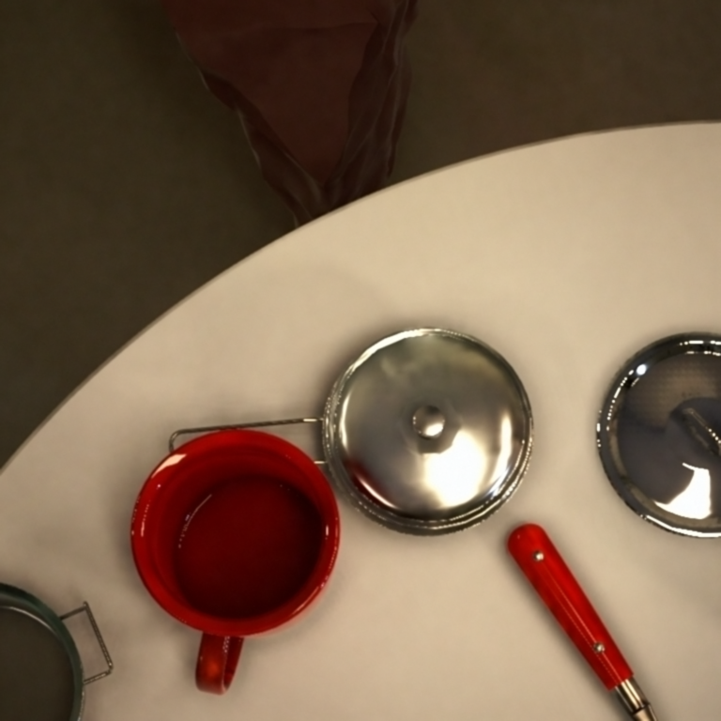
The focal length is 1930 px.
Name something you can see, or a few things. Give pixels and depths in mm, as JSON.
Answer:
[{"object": "round metal cookware", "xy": [400, 459], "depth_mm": 891}, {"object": "red handled utensil", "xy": [605, 666], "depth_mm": 892}, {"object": "red mug", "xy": [239, 514], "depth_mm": 920}, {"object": "small steel pan", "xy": [459, 529], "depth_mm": 890}]

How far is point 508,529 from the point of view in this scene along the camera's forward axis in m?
0.917

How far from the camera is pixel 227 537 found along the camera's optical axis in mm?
918

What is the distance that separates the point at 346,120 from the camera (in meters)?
1.393

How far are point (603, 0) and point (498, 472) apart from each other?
953mm

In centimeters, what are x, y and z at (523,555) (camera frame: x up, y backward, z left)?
(-9.1, -90.4, -7.6)

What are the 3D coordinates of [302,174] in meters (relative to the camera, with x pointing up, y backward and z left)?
(0.140, -1.451, 0.043)

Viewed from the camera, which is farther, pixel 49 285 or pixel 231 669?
pixel 49 285

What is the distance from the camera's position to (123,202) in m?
1.728

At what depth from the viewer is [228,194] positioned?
1726mm

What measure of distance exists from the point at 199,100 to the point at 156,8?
0.098m

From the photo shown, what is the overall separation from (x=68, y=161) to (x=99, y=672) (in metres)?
0.902

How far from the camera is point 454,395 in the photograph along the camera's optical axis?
89.6cm

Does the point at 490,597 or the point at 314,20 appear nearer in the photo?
the point at 490,597

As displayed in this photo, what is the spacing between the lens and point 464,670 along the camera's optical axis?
0.904 meters

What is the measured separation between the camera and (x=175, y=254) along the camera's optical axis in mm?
1716

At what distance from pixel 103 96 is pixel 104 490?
2.896ft

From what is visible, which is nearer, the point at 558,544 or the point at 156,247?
the point at 558,544
